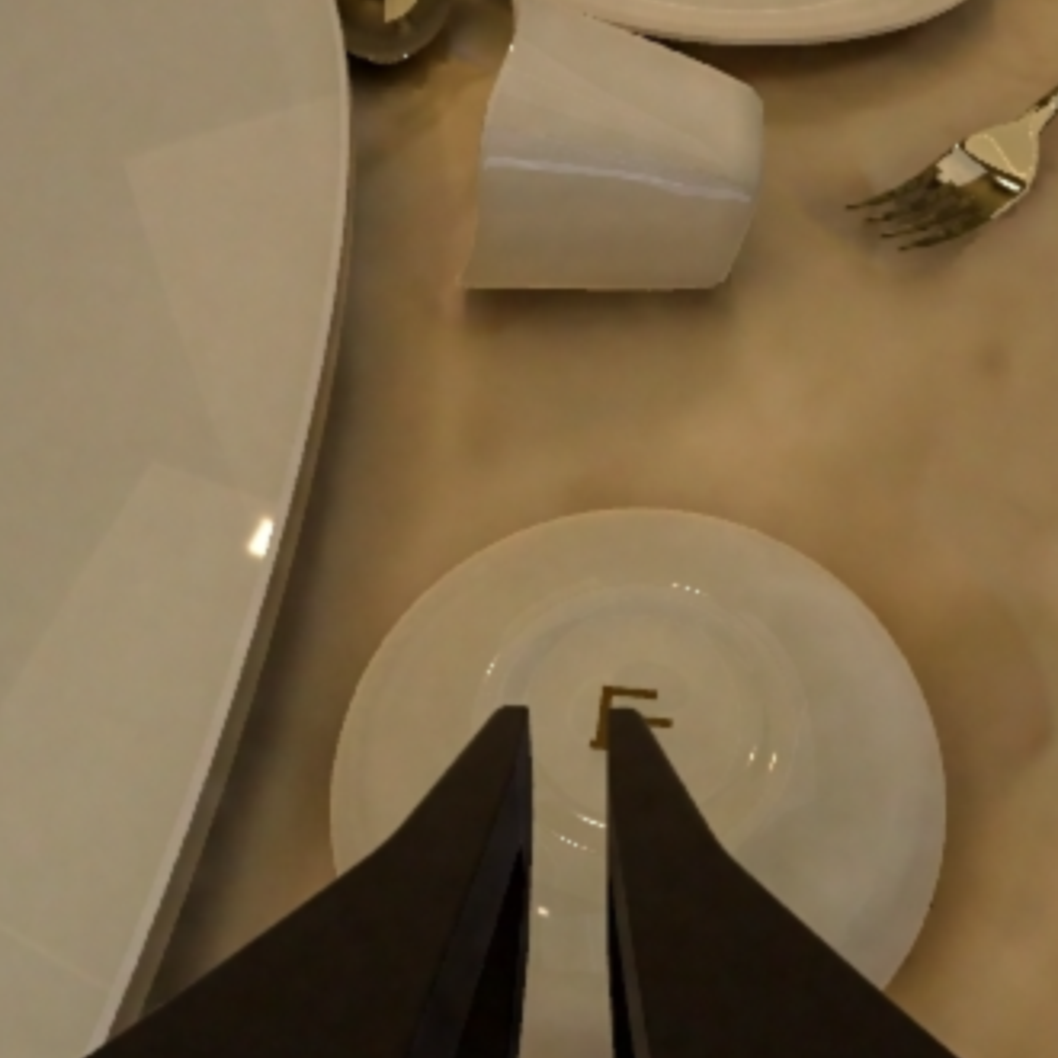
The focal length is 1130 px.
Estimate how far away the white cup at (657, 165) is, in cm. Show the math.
Physical size ≈ 6.6 cm
Endpoints: (481, 136), (762, 183)
Apparent size = √((762 - 481)² + (183 - 136)²) = 285 px
Distance = focal length · physical size / apparent size = 1130 · 6.6 / 285 = 26.2 cm
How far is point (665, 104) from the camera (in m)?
0.254
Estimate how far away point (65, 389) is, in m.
0.239
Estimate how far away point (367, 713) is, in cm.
18.8
